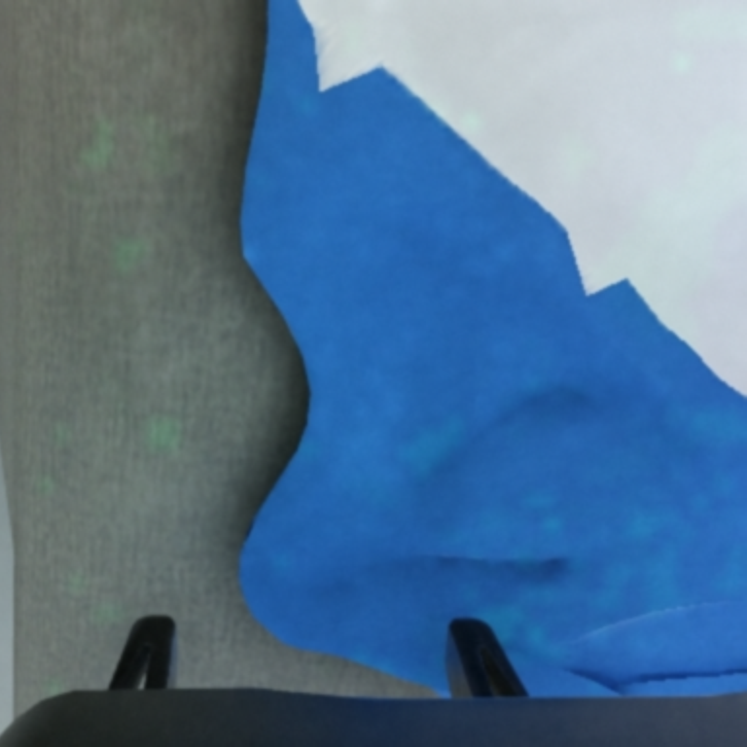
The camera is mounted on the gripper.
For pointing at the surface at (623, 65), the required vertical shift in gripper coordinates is up.
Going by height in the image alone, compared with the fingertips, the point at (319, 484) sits higher.
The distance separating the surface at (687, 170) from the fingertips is 0.080 meters.
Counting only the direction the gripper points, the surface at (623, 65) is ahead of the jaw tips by 0.020 meters.
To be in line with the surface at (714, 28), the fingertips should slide 0.046 meters to the right.
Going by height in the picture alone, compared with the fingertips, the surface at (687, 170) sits higher.
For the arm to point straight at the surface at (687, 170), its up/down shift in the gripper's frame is 0.061 meters up.
